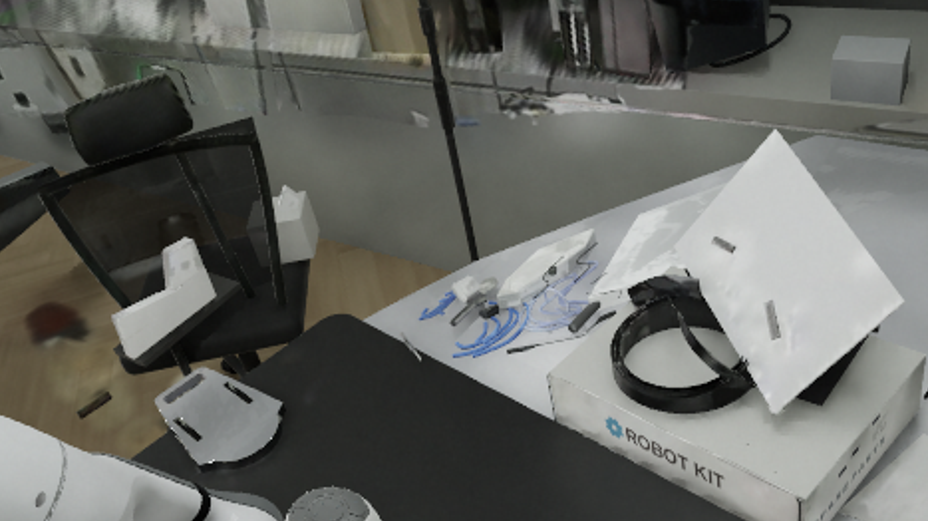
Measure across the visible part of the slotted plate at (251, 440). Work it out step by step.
Real size ~ 16.4 cm
Edge pixels: (182, 447), (258, 391)
Size in pixels = sqrt((258 - 182)**2 + (447 - 391)**2) = 94 px
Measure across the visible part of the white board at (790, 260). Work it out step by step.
Real size ~ 22.1 cm
Edge pixels: (715, 316), (844, 220)
Size in pixels = sqrt((844 - 715)**2 + (316 - 220)**2) = 161 px
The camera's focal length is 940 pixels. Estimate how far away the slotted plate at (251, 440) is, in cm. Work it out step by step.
Distance = focal length * real size / size in pixels = 940 * 16.4 / 94 = 164.0 cm
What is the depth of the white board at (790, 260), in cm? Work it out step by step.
Distance = focal length * real size / size in pixels = 940 * 22.1 / 161 = 129.0 cm
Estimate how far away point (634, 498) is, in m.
1.34
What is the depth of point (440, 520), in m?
1.39
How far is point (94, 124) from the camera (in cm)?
203.4
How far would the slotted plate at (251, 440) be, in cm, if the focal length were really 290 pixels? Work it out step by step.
Distance = focal length * real size / size in pixels = 290 * 16.4 / 94 = 50.6 cm
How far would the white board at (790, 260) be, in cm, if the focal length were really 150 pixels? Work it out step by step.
Distance = focal length * real size / size in pixels = 150 * 22.1 / 161 = 20.6 cm
